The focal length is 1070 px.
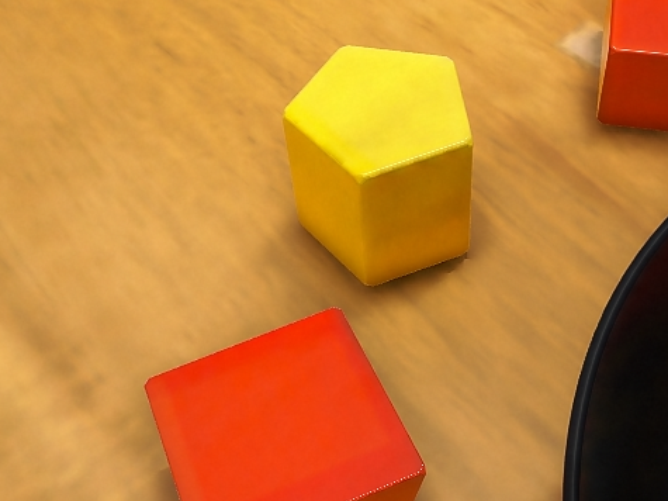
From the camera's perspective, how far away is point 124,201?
268 mm

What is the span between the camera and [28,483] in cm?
22.6

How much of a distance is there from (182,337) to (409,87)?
7.6cm

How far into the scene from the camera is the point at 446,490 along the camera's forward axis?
22.0 cm

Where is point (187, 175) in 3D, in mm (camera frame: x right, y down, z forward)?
(-37, -19, 272)

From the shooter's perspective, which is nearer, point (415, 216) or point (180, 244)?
point (415, 216)

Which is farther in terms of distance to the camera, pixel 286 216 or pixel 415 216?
pixel 286 216

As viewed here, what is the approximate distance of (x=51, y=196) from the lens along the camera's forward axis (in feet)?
0.887

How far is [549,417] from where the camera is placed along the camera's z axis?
0.747ft

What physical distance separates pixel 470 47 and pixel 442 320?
0.088m

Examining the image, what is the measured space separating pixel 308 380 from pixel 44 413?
0.224 feet

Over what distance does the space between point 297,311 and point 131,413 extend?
0.141ft

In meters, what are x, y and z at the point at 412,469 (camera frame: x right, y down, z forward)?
(0.014, 0.038, 0.188)

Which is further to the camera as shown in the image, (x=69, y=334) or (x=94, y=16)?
(x=94, y=16)

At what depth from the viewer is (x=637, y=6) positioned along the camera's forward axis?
0.260 m

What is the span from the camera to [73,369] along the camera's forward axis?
24.1 cm

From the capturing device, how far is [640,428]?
0.192 meters

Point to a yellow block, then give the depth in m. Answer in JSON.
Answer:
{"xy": [381, 190], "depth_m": 0.221}
